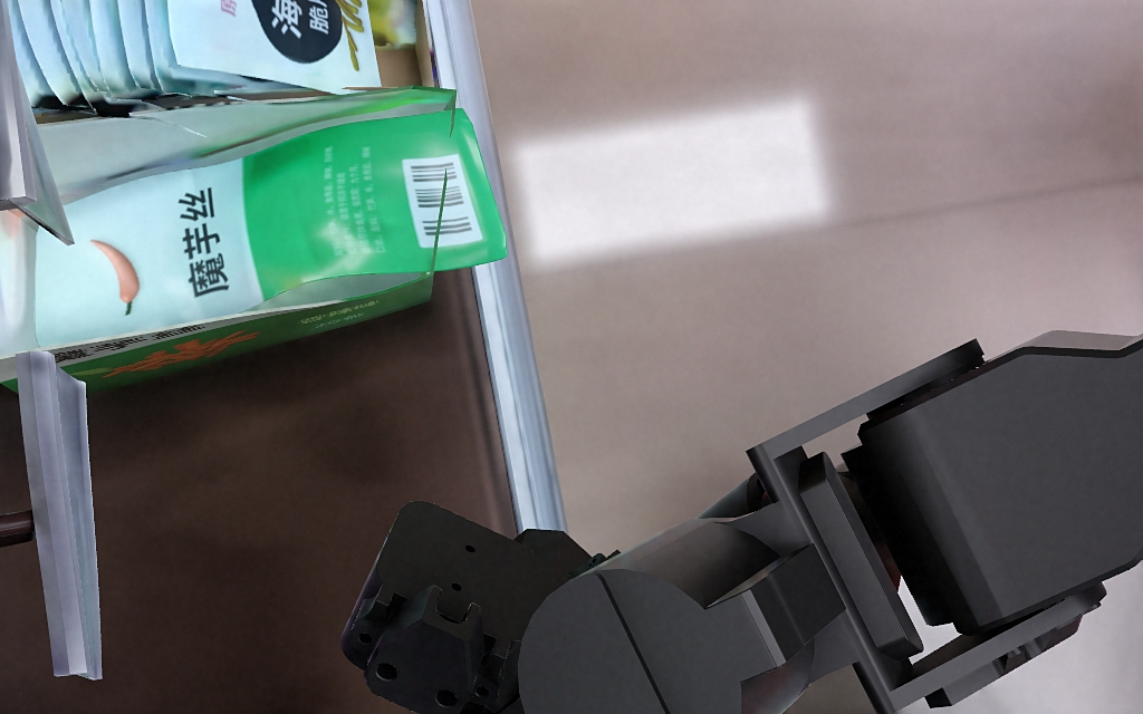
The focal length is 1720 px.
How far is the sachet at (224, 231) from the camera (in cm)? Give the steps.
Real size ≈ 17.2 cm
Edges: (35, 269), (488, 179)
Apparent size = √((488 − 35)² + (269 − 179)²) = 462 px
Depth = focal length × real size ÷ apparent size = 1720 × 17.2 ÷ 462 = 64.0 cm
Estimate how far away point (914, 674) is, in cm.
44.2
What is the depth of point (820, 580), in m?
0.43
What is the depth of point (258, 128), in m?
0.66
